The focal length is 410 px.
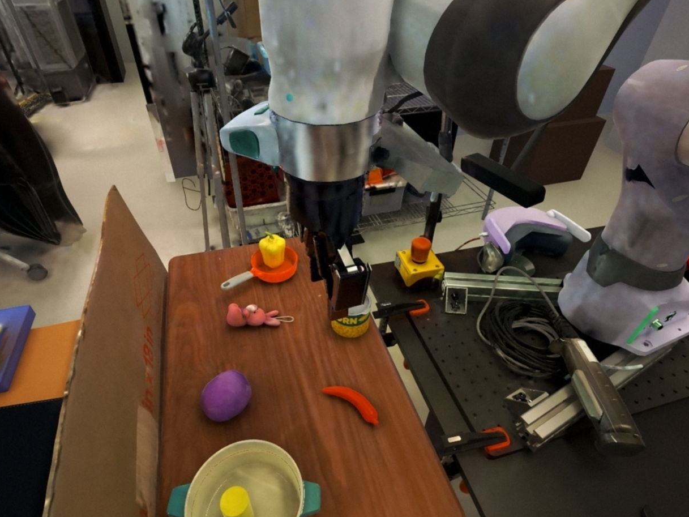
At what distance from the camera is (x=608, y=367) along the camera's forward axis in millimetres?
637

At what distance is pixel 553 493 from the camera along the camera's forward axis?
549 millimetres

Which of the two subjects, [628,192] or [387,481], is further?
[628,192]

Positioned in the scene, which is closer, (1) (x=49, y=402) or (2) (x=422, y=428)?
(2) (x=422, y=428)

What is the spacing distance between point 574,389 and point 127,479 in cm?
60.9

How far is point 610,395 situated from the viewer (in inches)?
22.38

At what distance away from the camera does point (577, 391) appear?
59.0 cm

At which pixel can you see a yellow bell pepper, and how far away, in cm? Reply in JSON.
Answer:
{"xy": [272, 251], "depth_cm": 76.8}

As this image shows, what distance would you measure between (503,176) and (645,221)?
0.209 m

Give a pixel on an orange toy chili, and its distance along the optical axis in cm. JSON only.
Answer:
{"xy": [366, 413], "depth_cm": 56.1}

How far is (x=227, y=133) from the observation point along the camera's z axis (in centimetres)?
33.5

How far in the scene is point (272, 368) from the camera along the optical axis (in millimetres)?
632

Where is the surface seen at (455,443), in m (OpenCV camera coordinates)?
(0.148, 0.248, 0.551)

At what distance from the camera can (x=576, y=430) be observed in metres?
0.607

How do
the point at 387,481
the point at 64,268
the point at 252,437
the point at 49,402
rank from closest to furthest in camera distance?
1. the point at 387,481
2. the point at 252,437
3. the point at 49,402
4. the point at 64,268

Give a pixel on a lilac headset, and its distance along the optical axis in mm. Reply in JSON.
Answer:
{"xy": [542, 231], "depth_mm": 896}

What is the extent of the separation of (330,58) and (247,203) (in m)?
1.778

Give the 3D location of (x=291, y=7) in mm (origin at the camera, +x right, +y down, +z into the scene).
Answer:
(-31, -146, 239)

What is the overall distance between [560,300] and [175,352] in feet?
2.158

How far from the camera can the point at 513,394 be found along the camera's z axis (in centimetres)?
64.0

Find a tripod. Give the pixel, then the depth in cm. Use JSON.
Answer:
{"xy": [199, 86], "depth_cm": 140.6}

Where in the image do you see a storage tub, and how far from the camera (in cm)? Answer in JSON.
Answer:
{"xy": [379, 205], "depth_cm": 204.6}

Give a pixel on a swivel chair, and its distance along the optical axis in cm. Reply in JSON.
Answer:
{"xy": [23, 190], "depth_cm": 166.8}
